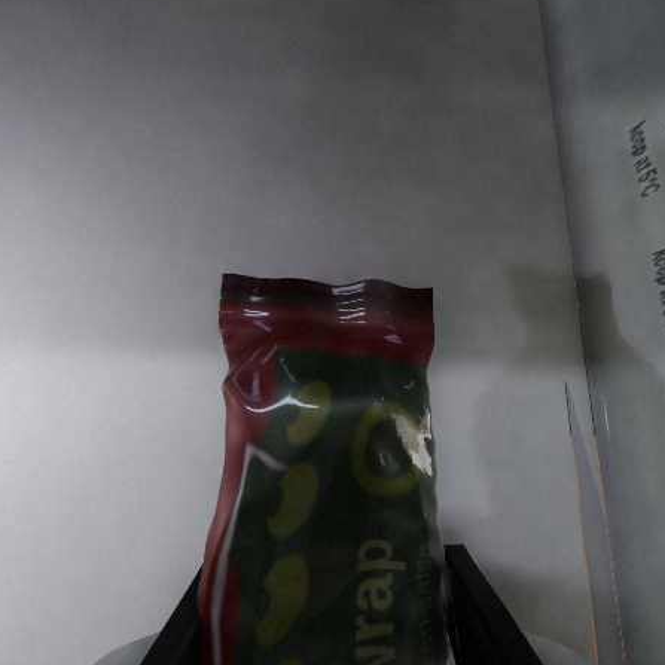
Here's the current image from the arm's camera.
Give the depth of point [464, 213] relative to the camera. (Unit: millimetres) -> approximately 143 mm
From where this photo was taken, how far away is point [332, 243]? (Unit: millimetres) -> approximately 139 mm
How much distance separates the camera from point [317, 353]? (Unit: millimetres) -> approximately 74 mm
Depth comparison between point [530, 237] and point [342, 369]: which is farther? -> point [530, 237]
Looking at this photo, would you say point [204, 430] is nearer to the camera than point [348, 155]? Reply YES or NO. -> YES
How distant is point [348, 155] from point [464, 213]? (Unit: millimetres) -> approximately 71 mm
